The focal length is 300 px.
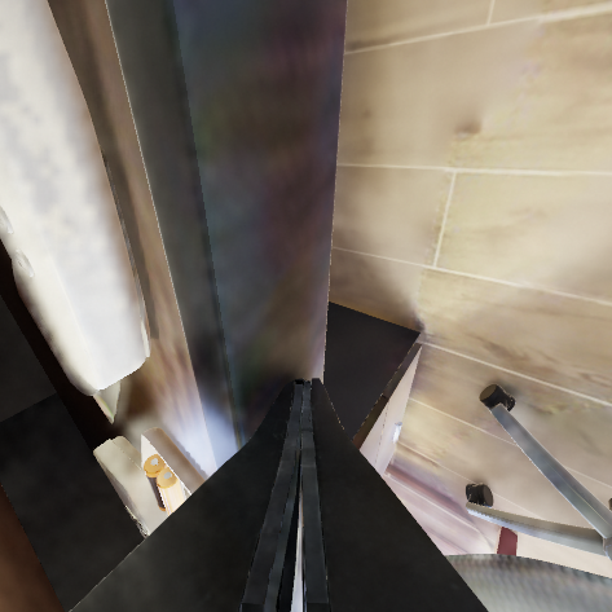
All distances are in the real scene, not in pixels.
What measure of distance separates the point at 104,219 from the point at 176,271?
0.072ft

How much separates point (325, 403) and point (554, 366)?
727 mm

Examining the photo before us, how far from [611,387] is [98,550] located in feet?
2.799

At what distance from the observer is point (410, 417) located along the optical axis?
0.878 metres

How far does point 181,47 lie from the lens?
1.52 inches

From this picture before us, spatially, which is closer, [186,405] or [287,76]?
[287,76]

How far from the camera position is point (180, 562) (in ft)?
0.119

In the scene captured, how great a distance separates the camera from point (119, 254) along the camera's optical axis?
0.236 feet

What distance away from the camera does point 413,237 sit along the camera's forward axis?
2.147 feet

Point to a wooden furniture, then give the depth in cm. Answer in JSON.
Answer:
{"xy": [397, 382], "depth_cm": 59.6}

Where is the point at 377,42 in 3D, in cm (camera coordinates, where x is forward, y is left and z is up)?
(54.1, -12.9, 48.5)

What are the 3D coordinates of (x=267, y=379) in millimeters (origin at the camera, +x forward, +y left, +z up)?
(83, 11, -21)

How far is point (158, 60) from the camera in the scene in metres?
0.041

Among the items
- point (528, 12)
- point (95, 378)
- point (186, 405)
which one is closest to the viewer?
point (95, 378)

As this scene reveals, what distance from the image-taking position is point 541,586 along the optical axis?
13.55 inches

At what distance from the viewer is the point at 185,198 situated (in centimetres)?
5.0

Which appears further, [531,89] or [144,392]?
[531,89]

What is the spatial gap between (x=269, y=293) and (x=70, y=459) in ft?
1.835
